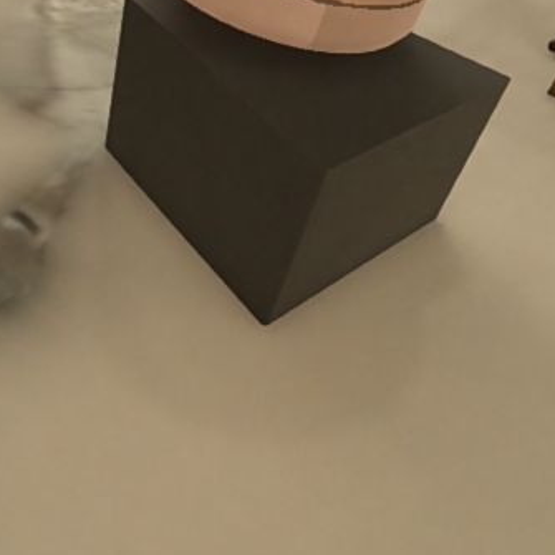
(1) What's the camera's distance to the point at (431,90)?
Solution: About 64.7 cm.
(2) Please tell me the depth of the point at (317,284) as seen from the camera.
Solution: About 64.4 cm.
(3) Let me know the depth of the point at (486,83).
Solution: About 67.9 cm.
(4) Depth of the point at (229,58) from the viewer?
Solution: About 60.3 cm.
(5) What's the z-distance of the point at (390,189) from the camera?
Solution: About 63.8 cm.
